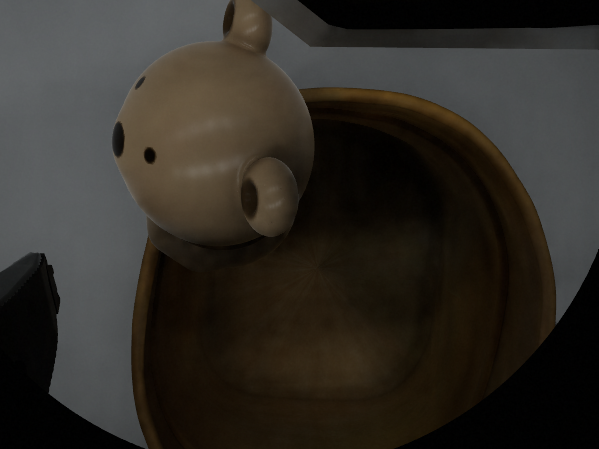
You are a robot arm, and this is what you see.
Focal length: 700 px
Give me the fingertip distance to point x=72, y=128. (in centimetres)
Approx. 9.6 centimeters.

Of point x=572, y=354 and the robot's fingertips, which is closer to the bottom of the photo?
Point x=572, y=354.

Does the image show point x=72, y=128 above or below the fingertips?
Above.

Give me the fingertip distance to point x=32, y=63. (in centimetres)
Approx. 10.9 centimeters.

